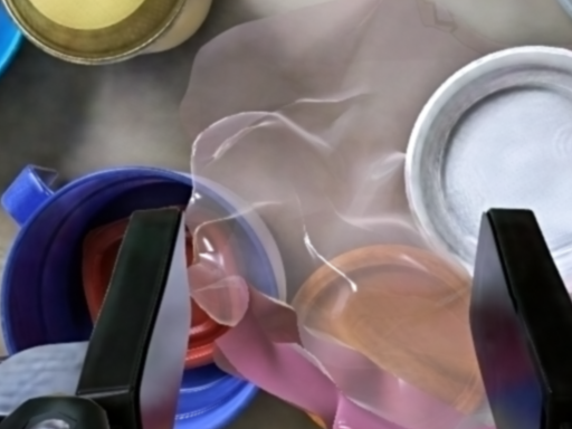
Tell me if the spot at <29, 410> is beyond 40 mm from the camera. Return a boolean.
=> true
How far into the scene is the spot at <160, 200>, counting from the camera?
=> 35.9 cm
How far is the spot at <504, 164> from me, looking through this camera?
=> 33.8 cm
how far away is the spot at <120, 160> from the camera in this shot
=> 36.5 cm
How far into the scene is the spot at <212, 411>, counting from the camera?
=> 33.7 cm
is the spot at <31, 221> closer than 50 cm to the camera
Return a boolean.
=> true
